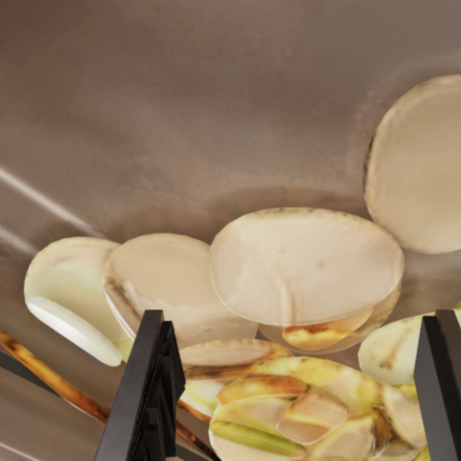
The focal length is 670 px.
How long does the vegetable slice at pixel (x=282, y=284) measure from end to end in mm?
~49 millimeters.
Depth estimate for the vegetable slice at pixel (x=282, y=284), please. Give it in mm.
~169 millimeters.
